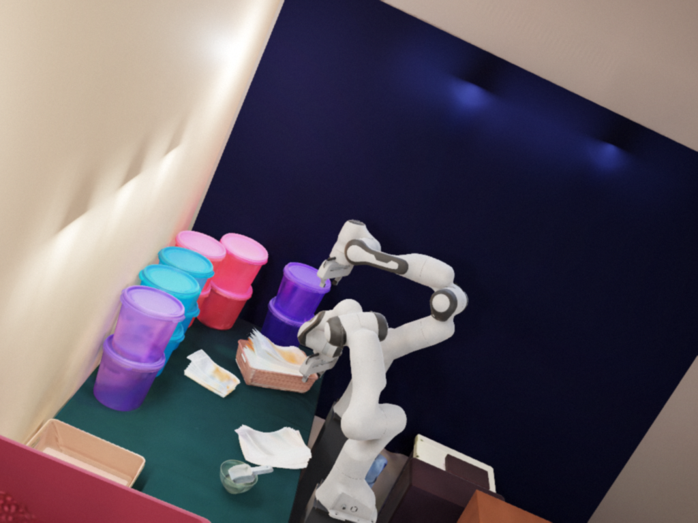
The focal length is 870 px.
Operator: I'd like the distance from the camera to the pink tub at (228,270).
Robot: 3.60 metres
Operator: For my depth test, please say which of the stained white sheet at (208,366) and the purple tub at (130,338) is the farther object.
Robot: the stained white sheet
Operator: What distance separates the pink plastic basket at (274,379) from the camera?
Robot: 3.42 metres
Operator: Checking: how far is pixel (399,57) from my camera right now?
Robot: 3.47 metres
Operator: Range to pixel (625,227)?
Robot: 3.58 metres
